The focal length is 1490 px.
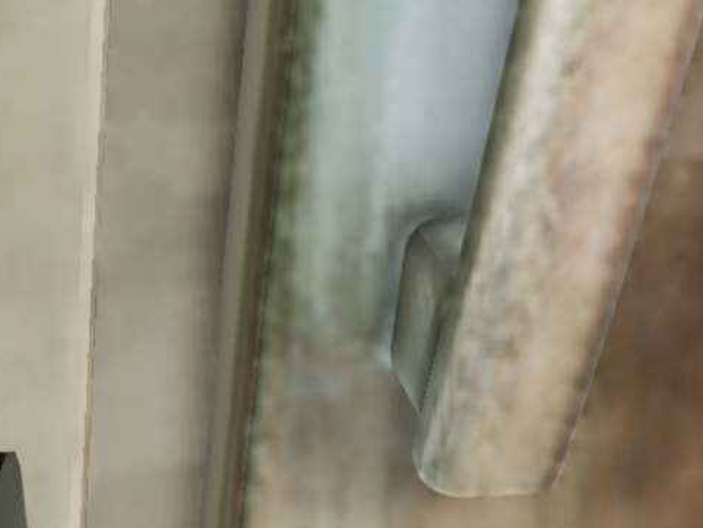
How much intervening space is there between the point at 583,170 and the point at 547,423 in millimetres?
38

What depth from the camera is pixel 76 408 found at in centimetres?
19.2

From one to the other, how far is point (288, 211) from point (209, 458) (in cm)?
5.7

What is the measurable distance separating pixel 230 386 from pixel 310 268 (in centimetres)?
2.9

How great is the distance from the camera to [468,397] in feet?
0.60

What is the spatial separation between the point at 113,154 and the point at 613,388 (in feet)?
0.28

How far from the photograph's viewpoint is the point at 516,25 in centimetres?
16.1

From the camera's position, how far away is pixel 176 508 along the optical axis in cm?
25.2

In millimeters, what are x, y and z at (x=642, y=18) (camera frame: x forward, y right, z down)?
(156, 31, -26)

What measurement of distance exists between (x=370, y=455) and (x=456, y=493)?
33 mm

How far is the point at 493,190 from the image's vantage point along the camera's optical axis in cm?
16.9

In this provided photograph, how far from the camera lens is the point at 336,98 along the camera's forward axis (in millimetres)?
196

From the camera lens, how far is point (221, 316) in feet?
0.76

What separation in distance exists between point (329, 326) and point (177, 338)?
37 mm

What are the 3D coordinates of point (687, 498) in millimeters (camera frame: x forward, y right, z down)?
(243, 55, 38)

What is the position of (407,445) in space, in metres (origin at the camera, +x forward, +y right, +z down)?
(0.224, 0.008, 0.027)

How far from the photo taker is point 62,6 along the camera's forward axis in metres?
0.17

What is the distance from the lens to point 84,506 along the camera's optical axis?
19.9cm
